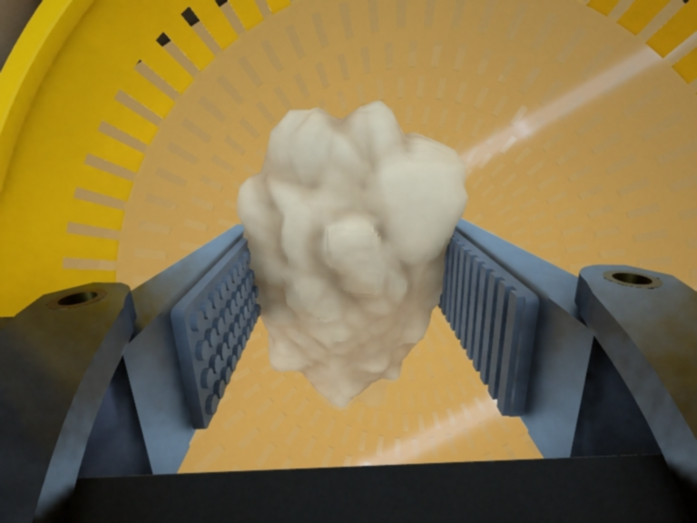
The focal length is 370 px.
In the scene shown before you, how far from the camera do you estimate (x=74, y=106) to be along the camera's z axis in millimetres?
105

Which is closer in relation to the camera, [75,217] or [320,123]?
[320,123]

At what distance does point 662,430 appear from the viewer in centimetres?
2.6

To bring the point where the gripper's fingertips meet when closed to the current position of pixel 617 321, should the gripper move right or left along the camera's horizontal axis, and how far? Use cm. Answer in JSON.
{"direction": "right", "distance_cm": 2.5}

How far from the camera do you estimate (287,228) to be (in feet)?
0.27

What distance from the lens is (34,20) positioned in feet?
0.30

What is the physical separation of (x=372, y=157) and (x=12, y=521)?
0.243 ft

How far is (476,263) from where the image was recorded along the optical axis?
72 mm

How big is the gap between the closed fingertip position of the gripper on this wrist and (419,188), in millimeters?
37

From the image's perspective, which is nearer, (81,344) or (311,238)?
(81,344)

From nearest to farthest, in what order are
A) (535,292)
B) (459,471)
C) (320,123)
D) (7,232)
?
(459,471), (535,292), (320,123), (7,232)

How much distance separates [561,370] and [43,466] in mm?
54

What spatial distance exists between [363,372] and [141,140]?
0.344ft

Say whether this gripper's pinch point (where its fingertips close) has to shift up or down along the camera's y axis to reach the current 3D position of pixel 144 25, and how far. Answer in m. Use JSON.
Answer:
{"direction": "up", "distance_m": 0.067}

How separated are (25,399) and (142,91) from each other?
11.8cm

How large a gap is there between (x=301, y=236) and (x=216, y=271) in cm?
2.0

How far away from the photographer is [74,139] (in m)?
0.11

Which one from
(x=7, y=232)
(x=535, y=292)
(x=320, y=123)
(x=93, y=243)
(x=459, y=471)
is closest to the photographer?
(x=459, y=471)

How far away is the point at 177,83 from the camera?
0.407 ft

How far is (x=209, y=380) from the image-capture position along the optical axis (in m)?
0.06

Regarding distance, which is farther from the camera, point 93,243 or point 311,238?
point 93,243

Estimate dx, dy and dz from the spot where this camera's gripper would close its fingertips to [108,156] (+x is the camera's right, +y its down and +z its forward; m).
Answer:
(-0.076, -0.033, 0.009)

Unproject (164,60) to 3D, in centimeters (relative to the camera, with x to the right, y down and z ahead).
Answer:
(-5.8, -6.3, 11.7)

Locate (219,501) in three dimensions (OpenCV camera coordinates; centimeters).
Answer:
(-0.8, 1.5, 2.4)

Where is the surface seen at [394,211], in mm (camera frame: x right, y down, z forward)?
(10, -11, 81)

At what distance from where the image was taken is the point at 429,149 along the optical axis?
0.08 meters

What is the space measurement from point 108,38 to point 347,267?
0.09 meters
